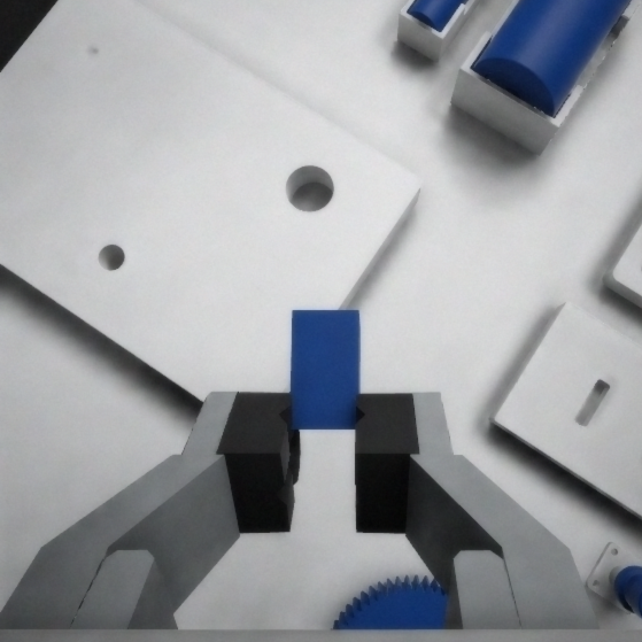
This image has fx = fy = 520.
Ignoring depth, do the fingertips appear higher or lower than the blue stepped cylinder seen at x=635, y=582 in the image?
Higher
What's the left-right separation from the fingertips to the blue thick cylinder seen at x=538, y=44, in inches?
Right: 2.4 inches
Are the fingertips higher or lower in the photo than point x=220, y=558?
Higher
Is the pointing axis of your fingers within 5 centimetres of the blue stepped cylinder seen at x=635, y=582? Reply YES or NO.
NO
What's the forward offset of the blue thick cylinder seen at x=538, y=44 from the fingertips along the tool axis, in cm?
11.7 centimetres
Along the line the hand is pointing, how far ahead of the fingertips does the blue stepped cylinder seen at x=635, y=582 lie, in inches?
0.8 inches
